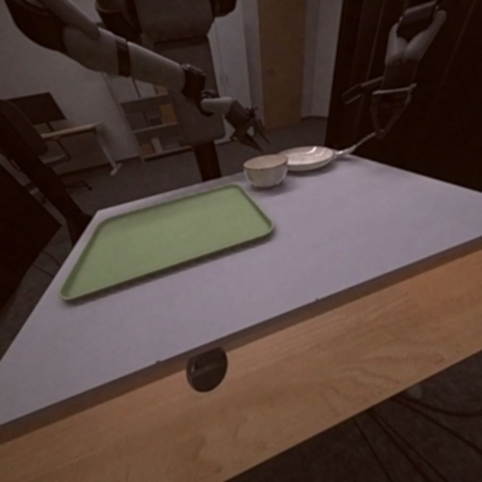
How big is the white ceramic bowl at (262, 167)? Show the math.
Actual size ≈ 10.5 cm
Opposite edges: (245, 175), (287, 169)
Apparent size = √((287 − 245)² + (175 − 169)²) = 42 px
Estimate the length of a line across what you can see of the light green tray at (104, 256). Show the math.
Actual size ≈ 39.0 cm
Opposite edges: (73, 265), (257, 204)
Apparent size = √((257 − 73)² + (265 − 204)²) = 194 px
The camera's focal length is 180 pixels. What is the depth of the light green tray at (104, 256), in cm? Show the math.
Distance = focal length × actual size / apparent size = 180 × 39.0 / 194 = 36.2 cm
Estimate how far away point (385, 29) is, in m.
1.192
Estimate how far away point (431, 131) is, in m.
1.091
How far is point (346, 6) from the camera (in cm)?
102.8
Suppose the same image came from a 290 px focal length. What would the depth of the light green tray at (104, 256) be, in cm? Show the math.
Distance = focal length × actual size / apparent size = 290 × 39.0 / 194 = 58.3 cm
